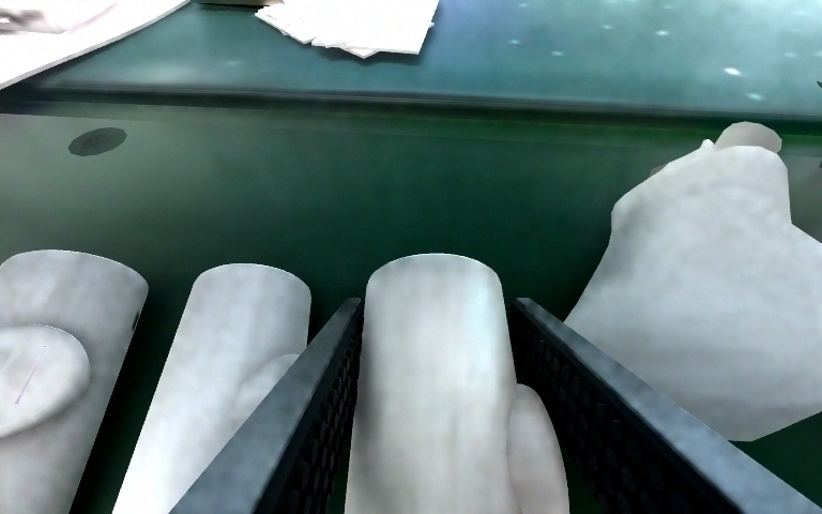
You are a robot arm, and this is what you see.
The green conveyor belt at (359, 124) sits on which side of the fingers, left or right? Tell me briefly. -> Relative to the end effector, the green conveyor belt at (359, 124) falls on the left.
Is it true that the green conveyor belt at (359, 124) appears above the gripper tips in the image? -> Yes.
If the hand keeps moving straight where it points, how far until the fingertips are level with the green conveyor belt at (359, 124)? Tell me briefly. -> The approach-axis offset between the TCP and the green conveyor belt at (359, 124) is 156 millimetres.
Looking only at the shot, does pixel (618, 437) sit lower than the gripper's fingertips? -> Yes.
